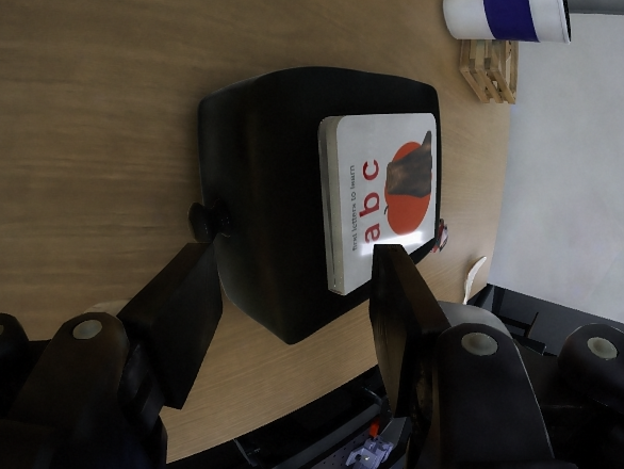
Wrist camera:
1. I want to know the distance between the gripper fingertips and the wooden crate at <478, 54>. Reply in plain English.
Roughly 435 mm.
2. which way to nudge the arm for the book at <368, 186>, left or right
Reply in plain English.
The answer is right.
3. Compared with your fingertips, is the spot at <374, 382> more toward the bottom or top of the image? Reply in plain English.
The spot at <374, 382> is closer to the bottom edge than the fingertips.
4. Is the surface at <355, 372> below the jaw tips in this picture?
Yes.
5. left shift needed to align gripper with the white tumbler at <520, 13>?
no
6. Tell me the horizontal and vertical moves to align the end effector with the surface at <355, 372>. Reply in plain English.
Move 47 mm right and 231 mm down.
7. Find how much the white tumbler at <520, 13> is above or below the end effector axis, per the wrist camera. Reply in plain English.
Looks like 184 mm up.
